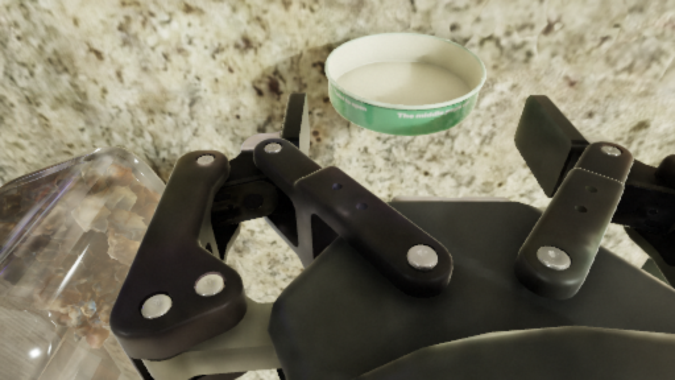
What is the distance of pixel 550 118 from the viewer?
13.4cm

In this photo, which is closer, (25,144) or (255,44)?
(255,44)

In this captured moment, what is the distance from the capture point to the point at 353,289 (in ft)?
0.254

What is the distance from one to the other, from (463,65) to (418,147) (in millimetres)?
67

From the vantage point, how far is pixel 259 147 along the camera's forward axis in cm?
11.3

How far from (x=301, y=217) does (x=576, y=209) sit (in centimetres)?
6.4

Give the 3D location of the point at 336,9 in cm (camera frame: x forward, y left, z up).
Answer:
(20.4, 0.0, 9.3)

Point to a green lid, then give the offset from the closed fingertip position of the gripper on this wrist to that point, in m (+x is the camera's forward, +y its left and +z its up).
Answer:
[380,73], offset (0.043, 0.007, 0.026)

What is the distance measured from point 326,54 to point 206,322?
177 millimetres

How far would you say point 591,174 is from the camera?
3.78 inches

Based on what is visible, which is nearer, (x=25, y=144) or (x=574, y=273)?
(x=574, y=273)

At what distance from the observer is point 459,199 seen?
0.100 meters

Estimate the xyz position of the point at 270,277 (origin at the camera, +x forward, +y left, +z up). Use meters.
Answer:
(0.337, 0.057, -0.075)

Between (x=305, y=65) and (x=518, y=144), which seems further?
(x=305, y=65)

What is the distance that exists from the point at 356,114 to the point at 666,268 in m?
0.116

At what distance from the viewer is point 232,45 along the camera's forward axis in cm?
21.5

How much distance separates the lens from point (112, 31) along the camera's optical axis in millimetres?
211

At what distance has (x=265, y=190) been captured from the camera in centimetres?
11.5
